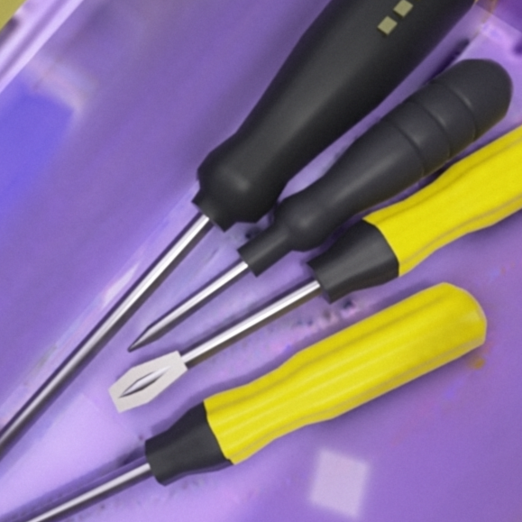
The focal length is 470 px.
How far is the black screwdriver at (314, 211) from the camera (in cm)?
10.8
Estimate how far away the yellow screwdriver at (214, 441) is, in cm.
10.4
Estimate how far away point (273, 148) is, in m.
0.11
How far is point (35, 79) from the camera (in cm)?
6.9
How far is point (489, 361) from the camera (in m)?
0.11
